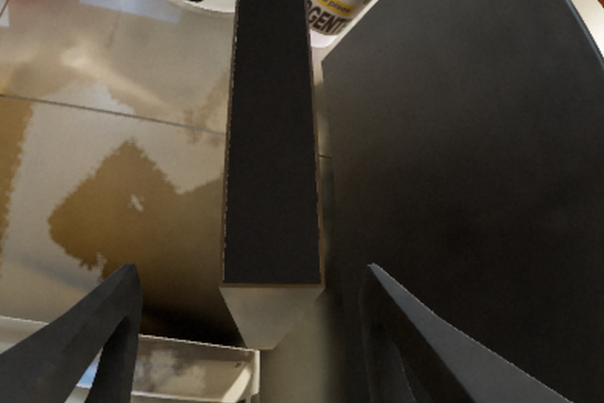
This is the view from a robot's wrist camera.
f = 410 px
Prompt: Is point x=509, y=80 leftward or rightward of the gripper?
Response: From what I can see, right.

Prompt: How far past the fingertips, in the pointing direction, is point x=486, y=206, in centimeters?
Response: 6.4 cm along the approach axis.

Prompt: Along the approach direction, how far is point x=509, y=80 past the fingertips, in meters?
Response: Around 0.094 m forward.

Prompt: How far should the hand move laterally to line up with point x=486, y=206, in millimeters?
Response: About 113 mm right.

